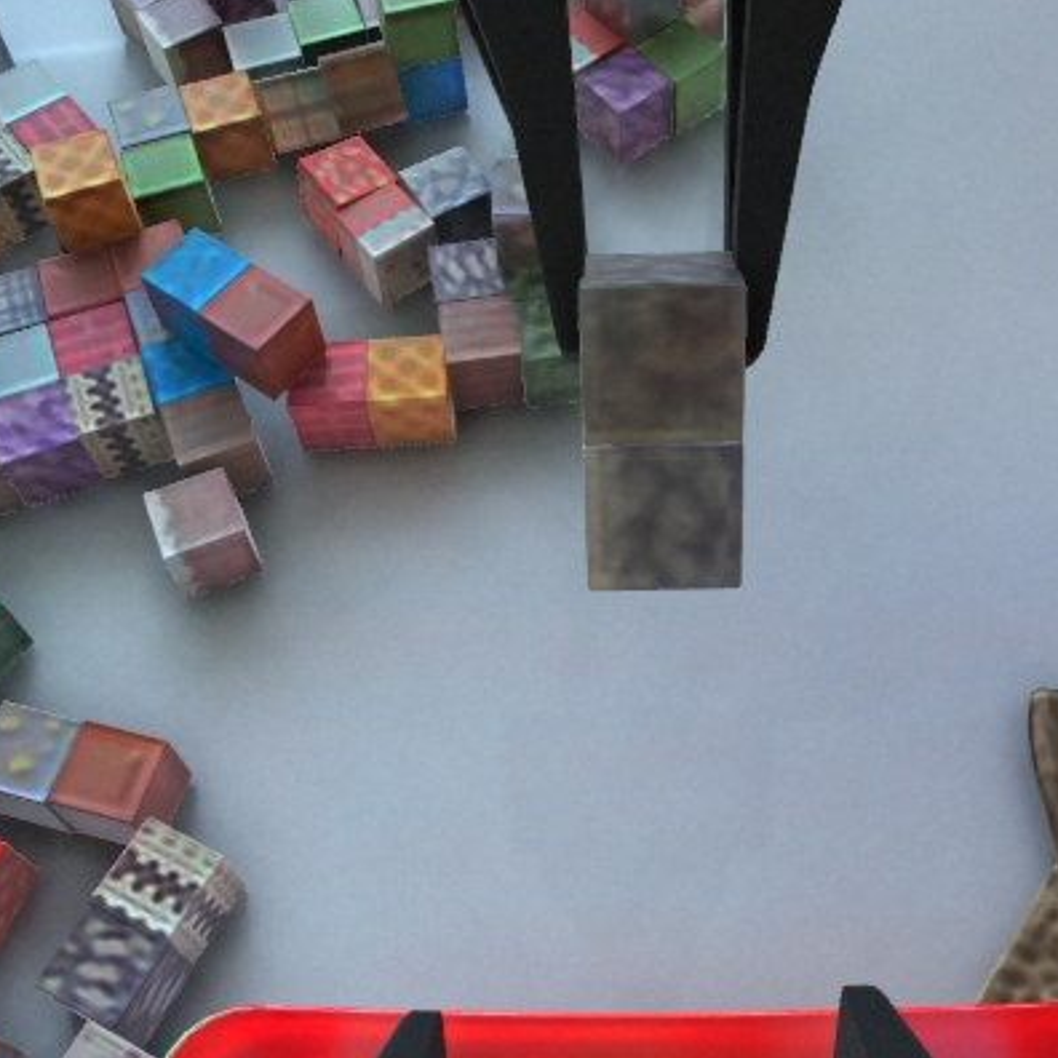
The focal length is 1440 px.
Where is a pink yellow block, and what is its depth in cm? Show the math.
Position in the image: (367, 391)
Opposite edges: (285, 398), (451, 388)
Apparent size = sqrt((451 - 285)^2 + (398 - 388)^2) = 166 px
Physical size ≈ 4.2 cm
Depth = focal length * physical size / apparent size = 1440 * 4.2 / 166 = 36.4 cm
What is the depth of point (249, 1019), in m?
0.201
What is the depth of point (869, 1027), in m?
0.116
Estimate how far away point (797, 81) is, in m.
0.169
